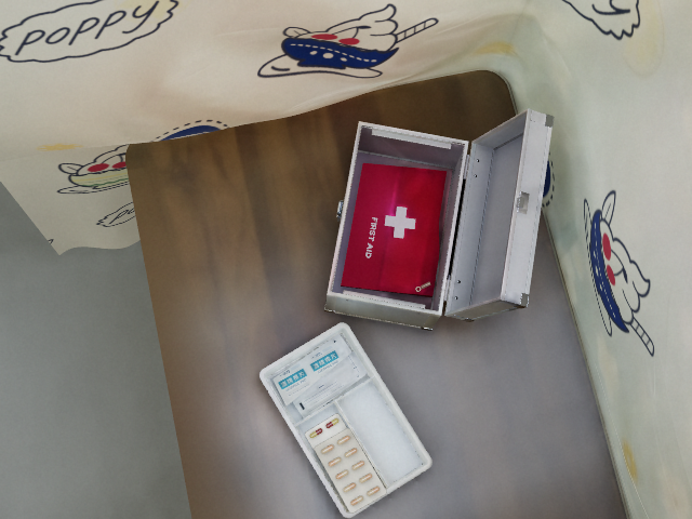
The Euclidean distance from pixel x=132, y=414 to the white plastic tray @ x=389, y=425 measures 0.9 m.
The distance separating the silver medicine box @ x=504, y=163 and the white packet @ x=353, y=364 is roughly 0.4 m.
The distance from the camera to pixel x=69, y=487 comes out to 2.3 m.
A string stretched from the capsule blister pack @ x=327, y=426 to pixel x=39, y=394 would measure 1.0 m.
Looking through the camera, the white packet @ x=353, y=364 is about 1.6 m away.
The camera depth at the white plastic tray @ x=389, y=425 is 1.6 m.
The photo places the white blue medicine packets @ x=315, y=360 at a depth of 1.6 m.
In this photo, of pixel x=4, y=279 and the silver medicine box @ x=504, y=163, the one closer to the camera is the silver medicine box @ x=504, y=163.
